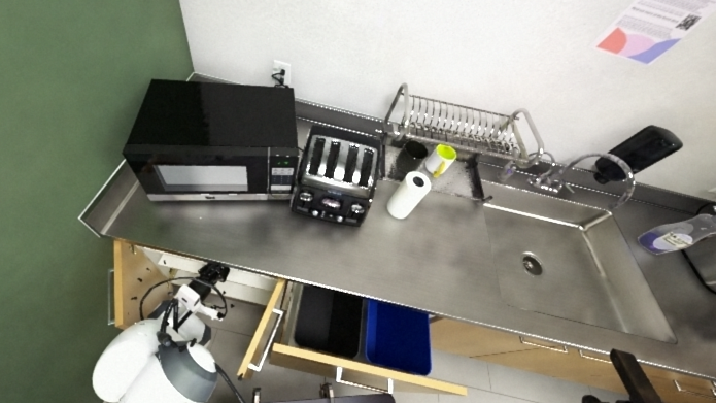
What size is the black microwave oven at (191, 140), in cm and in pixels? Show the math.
Actual span ≈ 47.6 cm
Edge pixels: (128, 140), (297, 140)
Apparent span = 297 - 128 = 169 px
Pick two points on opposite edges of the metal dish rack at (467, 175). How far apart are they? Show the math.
Actual span ≈ 34.7 cm
Edge pixels: (447, 194), (467, 106)
Apparent span = sqrt((467 - 447)^2 + (194 - 106)^2) = 90 px
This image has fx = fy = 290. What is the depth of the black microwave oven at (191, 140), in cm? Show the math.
Distance from the camera = focal length * actual span / apparent span = 290 * 47.6 / 169 = 81.7 cm
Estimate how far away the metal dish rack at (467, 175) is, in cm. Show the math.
Distance from the camera = focal length * actual span / apparent span = 290 * 34.7 / 90 = 111.8 cm
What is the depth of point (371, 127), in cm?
132.4
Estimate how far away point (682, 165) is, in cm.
120.0
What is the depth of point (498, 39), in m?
0.953
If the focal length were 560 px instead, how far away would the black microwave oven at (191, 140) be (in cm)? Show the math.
Distance from the camera = focal length * actual span / apparent span = 560 * 47.6 / 169 = 157.7 cm
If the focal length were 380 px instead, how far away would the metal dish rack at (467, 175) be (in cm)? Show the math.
Distance from the camera = focal length * actual span / apparent span = 380 * 34.7 / 90 = 146.5 cm
